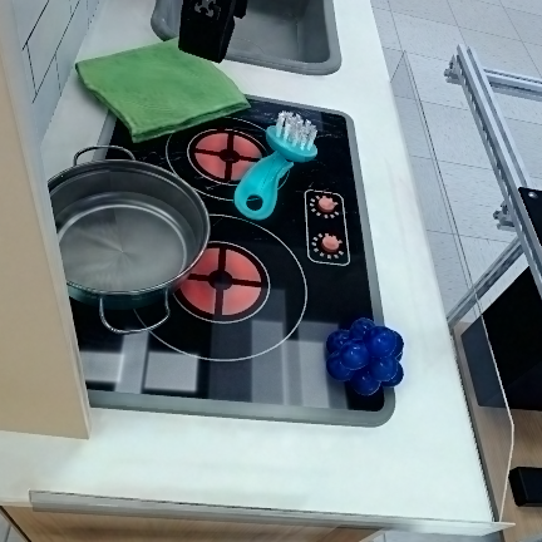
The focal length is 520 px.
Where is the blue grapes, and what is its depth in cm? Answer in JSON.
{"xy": [371, 346], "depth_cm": 27.8}
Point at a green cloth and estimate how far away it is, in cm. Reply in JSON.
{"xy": [158, 88], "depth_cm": 40.3}
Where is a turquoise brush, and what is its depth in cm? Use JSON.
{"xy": [294, 133], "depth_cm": 38.2}
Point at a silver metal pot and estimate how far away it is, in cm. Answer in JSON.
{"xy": [119, 232], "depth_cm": 32.0}
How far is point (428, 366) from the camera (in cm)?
32.0
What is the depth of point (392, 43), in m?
1.992
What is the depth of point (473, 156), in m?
1.667
